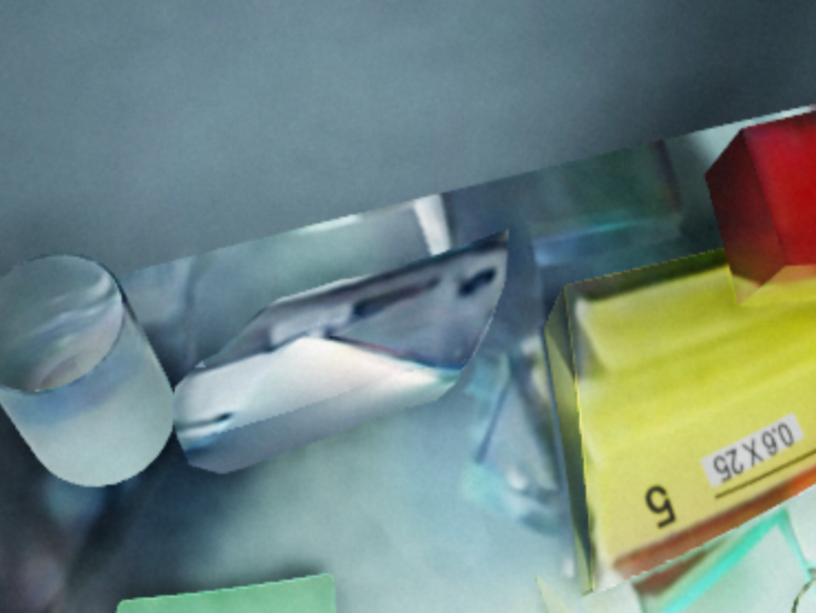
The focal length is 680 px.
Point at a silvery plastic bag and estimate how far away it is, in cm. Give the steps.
Location: (330, 333)
Opposite edges: (172, 414), (497, 300)
Size in the image = sqrt((497 - 172)^2 + (414 - 300)^2) = 344 px
Real size: about 10.3 cm
Distance from the camera = focal length * real size / size in the image = 680 * 10.3 / 344 = 20.4 cm
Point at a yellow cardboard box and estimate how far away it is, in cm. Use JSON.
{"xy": [772, 403], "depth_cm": 21.8}
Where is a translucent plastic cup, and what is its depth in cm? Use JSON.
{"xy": [82, 428], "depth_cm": 18.7}
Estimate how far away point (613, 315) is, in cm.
23.4
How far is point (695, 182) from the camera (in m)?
0.318
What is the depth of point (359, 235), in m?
0.290
